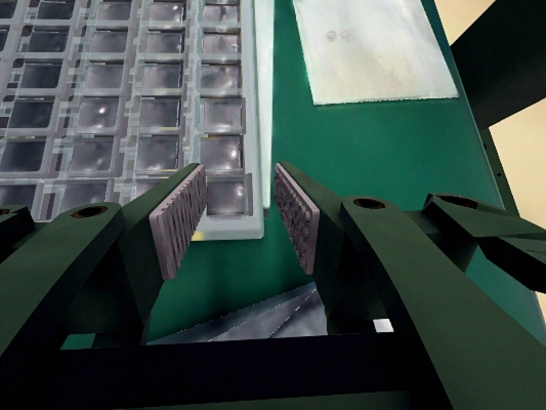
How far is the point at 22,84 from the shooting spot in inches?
4.72

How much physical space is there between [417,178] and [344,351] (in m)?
0.204

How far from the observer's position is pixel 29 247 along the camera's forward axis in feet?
0.087

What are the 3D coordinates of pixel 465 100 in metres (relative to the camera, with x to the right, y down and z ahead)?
(0.177, -0.097, 0.213)

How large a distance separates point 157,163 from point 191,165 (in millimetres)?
34

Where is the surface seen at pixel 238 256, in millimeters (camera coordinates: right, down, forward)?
(-28, 39, 152)

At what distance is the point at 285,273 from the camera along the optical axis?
155 millimetres

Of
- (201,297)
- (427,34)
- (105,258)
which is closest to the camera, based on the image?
(105,258)

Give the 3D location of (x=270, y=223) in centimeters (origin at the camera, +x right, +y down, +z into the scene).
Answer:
(-0.4, 1.5, 16.1)

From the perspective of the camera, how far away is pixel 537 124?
1239 millimetres

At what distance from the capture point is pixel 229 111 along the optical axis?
5.34 inches

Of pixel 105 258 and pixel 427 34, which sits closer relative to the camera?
pixel 105 258

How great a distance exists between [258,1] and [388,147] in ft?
0.635

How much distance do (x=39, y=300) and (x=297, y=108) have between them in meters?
0.200

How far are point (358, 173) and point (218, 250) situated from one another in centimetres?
13.0

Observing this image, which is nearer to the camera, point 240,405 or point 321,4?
point 240,405

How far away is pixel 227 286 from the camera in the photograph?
14.7 centimetres

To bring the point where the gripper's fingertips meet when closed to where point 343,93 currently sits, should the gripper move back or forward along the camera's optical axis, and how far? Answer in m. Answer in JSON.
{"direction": "forward", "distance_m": 0.078}

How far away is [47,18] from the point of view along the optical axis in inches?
5.23

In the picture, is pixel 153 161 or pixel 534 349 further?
pixel 153 161

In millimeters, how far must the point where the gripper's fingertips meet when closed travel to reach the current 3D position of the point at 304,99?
120

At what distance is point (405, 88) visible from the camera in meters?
0.205

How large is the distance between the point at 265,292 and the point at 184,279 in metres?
0.060

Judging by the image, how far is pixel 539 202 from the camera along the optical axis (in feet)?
3.700

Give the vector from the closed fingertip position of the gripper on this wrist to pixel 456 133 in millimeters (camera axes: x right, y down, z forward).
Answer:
(181, -51, 86)

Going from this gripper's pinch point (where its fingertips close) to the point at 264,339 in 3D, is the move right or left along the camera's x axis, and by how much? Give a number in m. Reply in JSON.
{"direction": "right", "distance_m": 0.019}

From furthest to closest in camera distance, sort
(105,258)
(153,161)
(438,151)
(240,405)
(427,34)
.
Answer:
(427,34) → (438,151) → (153,161) → (105,258) → (240,405)
